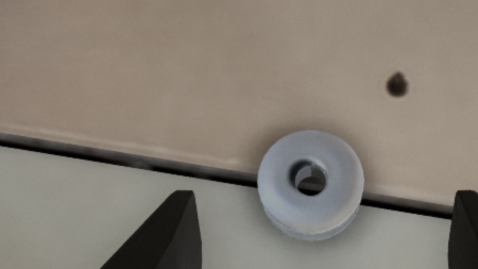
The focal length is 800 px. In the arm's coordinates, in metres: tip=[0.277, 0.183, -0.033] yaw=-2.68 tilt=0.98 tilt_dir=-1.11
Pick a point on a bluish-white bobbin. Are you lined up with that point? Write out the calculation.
Bluish-white bobbin: pixel (342, 200)
Going straight down, the gripper lands at: (324, 257)
Gap right in the picture ≈ 0.004 m
Gap up in the picture ≈ 0.009 m
Picture right, in the arm's axes = (cos(yaw), sin(yaw)) = (cos(-2.68), sin(-2.68)) = (-0.895, -0.445)
Picture up, in the arm's axes = (-sin(yaw), cos(yaw)) = (0.445, -0.895)
Move = gap right × picture right + gap up × picture up = 0.004 × (-0.895, -0.445) + 0.009 × (0.445, -0.895) = (0.000, -0.010) m
Target = tip + move = (0.277, 0.183) + (0.000, -0.010) = (0.277, 0.173) m
Distance to move = √(0.000² + (-0.010)²) = 0.010 m
Lined up (within 0.02 m)? 0.010 < 0.02, so yes
